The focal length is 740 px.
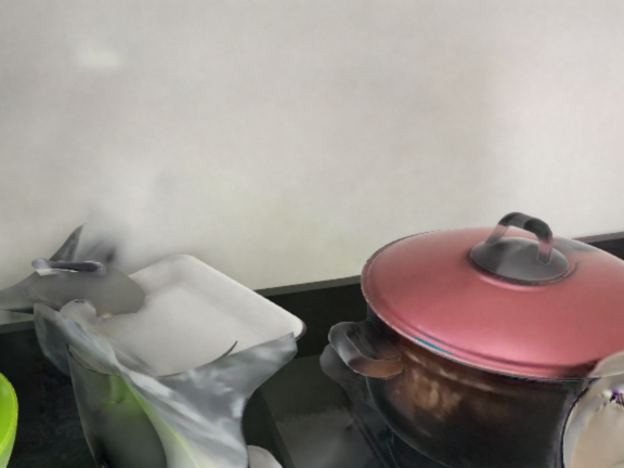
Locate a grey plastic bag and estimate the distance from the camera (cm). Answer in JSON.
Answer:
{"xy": [147, 429], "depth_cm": 56.6}

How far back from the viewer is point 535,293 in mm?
528

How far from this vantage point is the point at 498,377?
0.491 meters

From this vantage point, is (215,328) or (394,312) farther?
(215,328)

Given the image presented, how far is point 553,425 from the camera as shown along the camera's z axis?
50.3 centimetres

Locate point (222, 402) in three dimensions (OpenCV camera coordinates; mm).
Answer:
(-61, 116, 507)

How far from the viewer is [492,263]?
0.551 metres

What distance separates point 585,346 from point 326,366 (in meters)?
0.213

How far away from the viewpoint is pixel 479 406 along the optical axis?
50.6 cm

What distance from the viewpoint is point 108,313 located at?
629 mm

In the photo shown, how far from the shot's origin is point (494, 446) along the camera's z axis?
516 mm

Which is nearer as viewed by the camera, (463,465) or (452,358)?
(452,358)

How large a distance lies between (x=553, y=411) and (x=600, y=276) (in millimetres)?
121

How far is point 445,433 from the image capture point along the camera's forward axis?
0.528 meters

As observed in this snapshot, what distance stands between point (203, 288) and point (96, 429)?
0.485 feet

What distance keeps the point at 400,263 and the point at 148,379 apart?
8.42 inches

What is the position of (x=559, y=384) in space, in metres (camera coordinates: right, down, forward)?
(0.164, 0.099, 0.487)

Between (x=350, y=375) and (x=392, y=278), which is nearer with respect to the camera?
(x=392, y=278)
